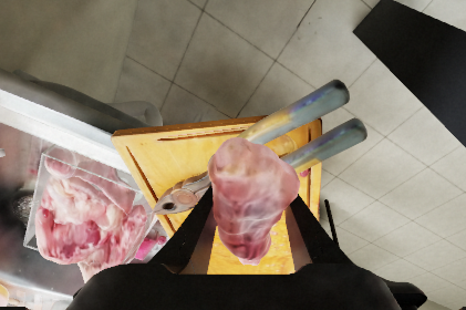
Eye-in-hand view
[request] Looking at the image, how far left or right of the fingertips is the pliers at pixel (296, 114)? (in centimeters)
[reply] right: 3.2
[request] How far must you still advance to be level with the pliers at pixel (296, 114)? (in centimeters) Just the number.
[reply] 5.3
